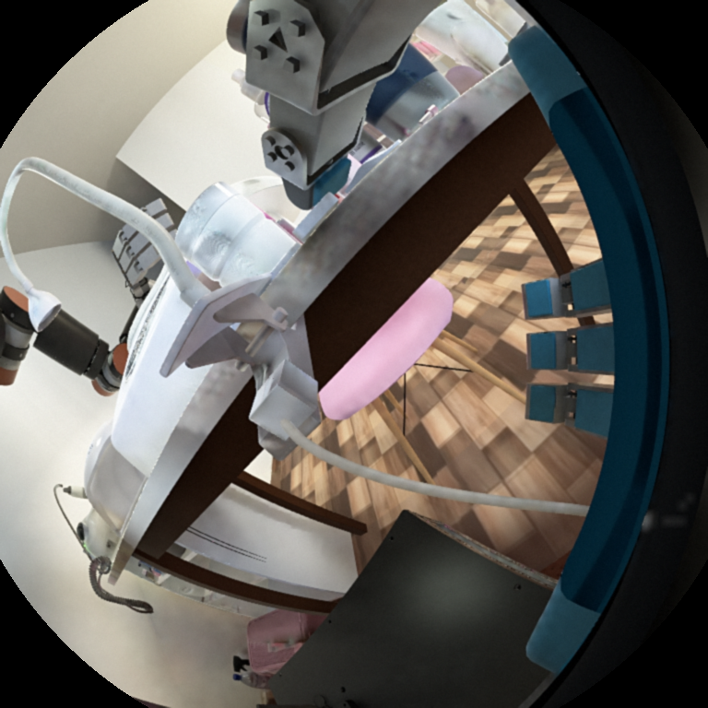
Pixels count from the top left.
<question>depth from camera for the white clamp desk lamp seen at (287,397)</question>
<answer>Somewhere near 2.6 inches.</answer>
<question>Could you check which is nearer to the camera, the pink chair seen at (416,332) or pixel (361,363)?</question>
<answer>The pink chair seen at (416,332), I think.</answer>
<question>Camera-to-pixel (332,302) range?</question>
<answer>I'd say 8.1 inches.</answer>
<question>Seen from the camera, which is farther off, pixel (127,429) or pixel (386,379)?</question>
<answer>Pixel (386,379), it's more distant.</answer>
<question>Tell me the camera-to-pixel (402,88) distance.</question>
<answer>Depth: 4.7 inches.</answer>
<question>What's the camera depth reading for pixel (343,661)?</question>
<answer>10.8 inches from the camera.</answer>
